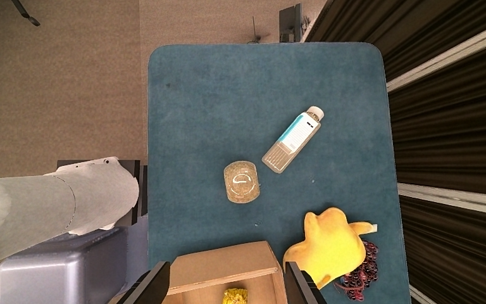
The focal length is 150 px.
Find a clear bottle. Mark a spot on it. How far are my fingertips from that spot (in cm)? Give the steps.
Where the fingertips would meet: pixel (228, 268), depth ≈ 11.7 cm
Clear bottle: pixel (286, 140), depth ≈ 37.7 cm
Ahead = object depth - fingertip depth = 37.7 - 11.7 = 26.0 cm
Right of the fingertips ≈ 12.2 cm
Down from the fingertips ≈ -11.8 cm
Straight-line distance = √(ahead² + right² + down²) = √(26.0² + 12.2² + (-11.8)²) = 31.0 cm
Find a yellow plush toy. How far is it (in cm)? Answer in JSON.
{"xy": [336, 256], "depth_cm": 32.3}
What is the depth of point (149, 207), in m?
0.412
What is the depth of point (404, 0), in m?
0.494
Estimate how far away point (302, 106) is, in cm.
44.1
